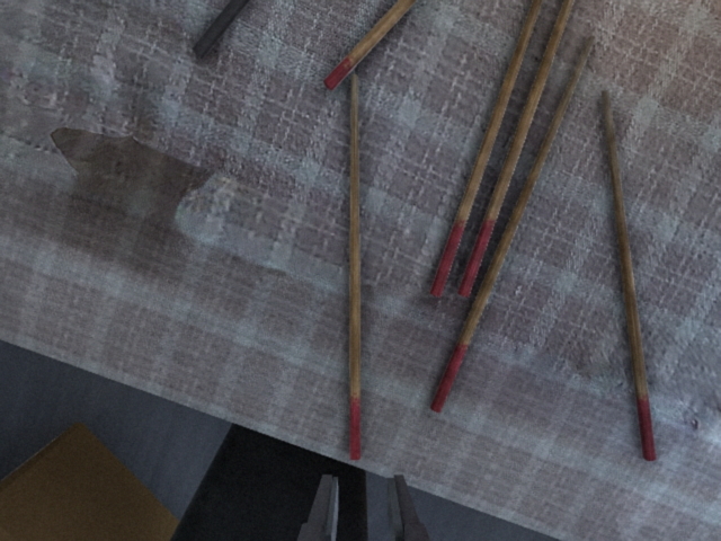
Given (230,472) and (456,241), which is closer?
(456,241)

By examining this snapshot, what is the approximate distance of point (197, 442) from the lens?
3.542ft

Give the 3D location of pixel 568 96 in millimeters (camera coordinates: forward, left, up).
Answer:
(220, -110, 93)

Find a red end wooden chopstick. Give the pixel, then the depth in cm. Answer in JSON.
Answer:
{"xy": [354, 251], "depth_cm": 23.3}

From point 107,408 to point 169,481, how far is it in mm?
254

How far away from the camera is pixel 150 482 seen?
1.100 meters

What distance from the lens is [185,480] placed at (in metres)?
1.100

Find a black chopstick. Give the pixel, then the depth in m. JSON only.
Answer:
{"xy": [219, 30], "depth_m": 0.210}

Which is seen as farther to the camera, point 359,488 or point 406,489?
point 359,488

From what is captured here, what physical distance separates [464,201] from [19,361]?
124.3 centimetres

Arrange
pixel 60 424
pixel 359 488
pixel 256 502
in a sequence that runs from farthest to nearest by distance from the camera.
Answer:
pixel 60 424
pixel 359 488
pixel 256 502

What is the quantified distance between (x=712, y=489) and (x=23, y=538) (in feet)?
3.572

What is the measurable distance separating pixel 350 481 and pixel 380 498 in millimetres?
805

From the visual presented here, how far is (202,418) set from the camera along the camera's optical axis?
1.067 m

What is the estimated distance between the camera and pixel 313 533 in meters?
0.130

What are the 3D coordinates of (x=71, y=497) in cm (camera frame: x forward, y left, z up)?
(91.7, 64.1, -50.3)

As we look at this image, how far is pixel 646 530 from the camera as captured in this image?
0.271 metres

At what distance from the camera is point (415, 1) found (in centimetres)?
21.1

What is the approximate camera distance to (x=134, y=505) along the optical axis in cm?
103.2
